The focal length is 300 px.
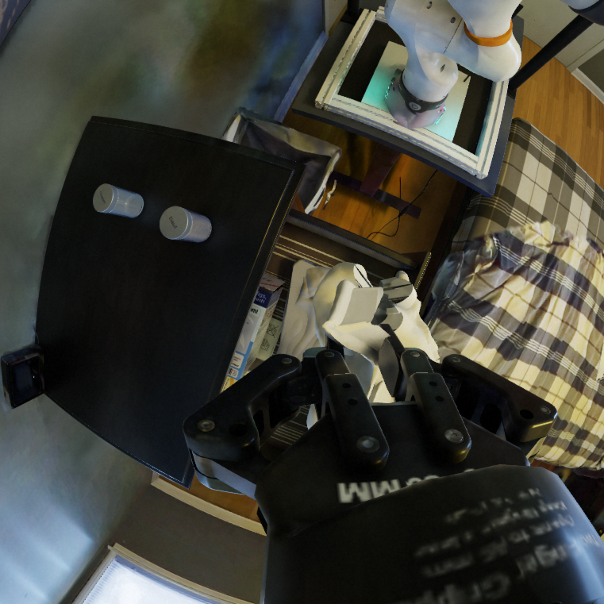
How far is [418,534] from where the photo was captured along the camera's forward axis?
0.030 metres

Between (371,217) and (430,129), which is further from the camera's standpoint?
(371,217)

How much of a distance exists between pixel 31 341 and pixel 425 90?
1060mm

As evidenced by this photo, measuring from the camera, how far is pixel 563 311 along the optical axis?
0.939 m

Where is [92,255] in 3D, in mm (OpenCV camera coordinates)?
(-401, -90, 465)

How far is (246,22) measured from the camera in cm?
69.7

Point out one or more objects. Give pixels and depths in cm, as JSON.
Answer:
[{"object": "small black box", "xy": [25, 386], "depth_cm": 45.0}]

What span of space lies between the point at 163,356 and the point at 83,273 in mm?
240

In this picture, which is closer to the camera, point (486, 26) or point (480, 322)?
point (486, 26)

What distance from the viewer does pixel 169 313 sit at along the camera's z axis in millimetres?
466

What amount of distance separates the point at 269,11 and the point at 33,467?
180.4 centimetres

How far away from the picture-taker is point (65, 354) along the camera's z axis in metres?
0.502

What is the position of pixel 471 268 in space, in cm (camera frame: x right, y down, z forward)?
(62.1, -12.2, 95.8)

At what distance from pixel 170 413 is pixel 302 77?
6.071 feet

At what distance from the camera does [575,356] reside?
3.148 ft

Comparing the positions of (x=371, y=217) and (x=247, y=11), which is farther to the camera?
(x=371, y=217)

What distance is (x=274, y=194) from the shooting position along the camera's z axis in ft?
1.404

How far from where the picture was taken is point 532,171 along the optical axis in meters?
0.874
